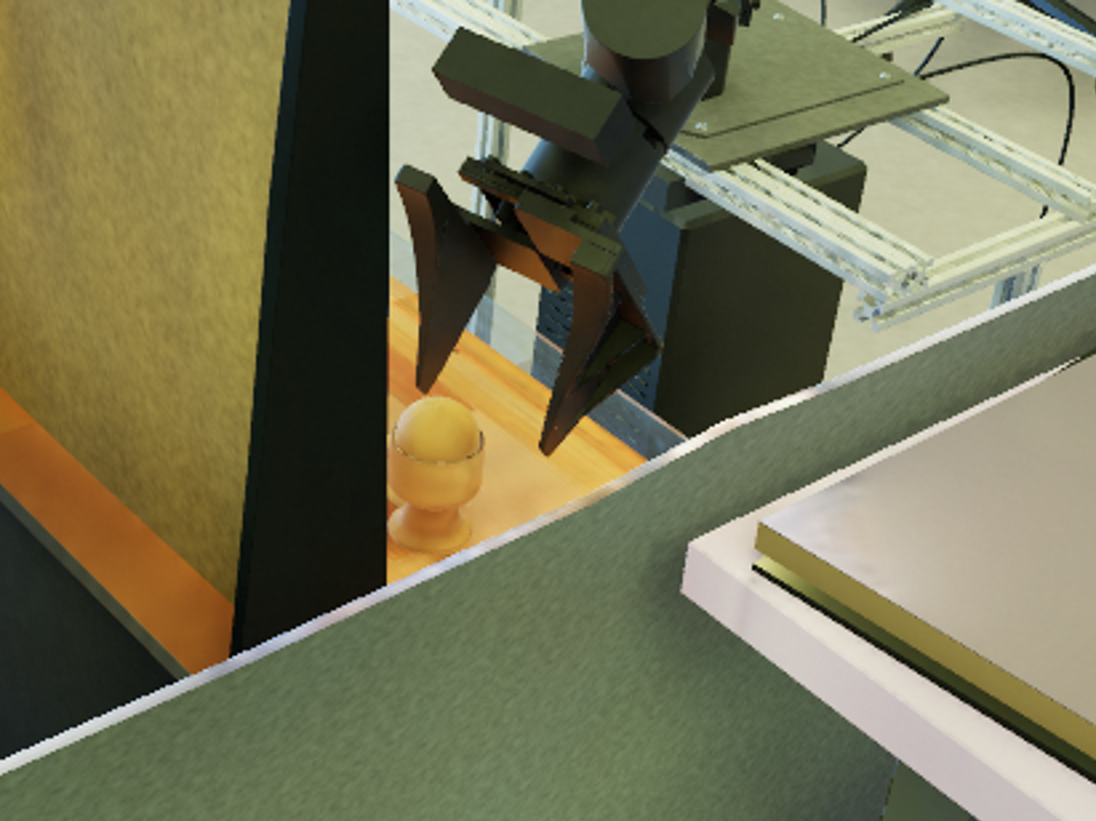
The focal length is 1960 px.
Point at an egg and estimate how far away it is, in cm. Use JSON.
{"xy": [436, 425], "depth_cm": 93.3}
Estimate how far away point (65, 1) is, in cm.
84.9
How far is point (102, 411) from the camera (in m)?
0.956
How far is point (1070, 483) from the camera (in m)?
0.768
